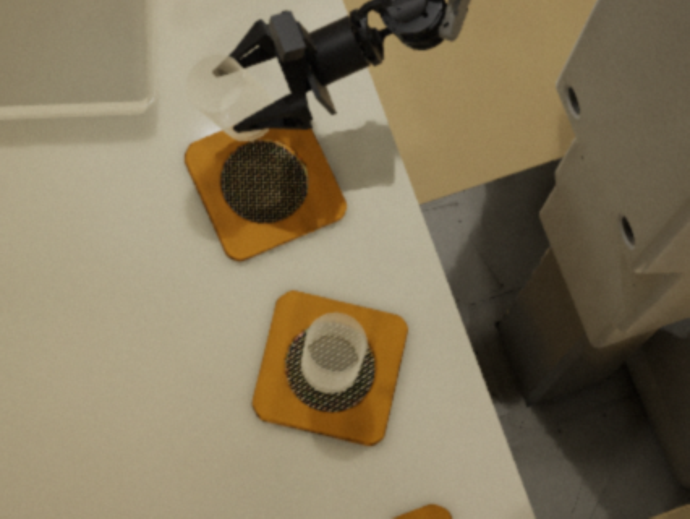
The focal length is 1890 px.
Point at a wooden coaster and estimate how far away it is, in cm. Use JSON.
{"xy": [258, 200], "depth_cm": 208.4}
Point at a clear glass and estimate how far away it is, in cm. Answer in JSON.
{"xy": [219, 93], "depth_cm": 200.5}
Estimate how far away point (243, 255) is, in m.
2.06
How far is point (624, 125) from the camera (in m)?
1.48
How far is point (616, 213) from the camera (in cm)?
157.5
